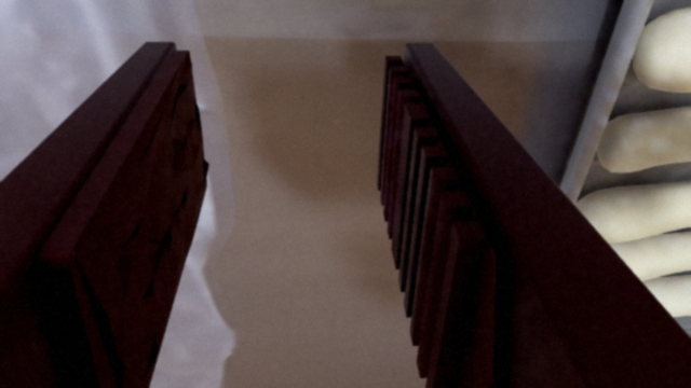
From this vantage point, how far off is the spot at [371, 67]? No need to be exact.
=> approx. 23 cm
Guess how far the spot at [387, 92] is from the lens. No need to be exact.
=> approx. 7 cm
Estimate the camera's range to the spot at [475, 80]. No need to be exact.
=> approx. 24 cm
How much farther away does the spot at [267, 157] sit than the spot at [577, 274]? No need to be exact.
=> approx. 24 cm
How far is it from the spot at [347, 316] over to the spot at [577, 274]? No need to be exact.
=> approx. 39 cm
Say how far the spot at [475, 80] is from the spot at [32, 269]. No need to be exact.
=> approx. 23 cm
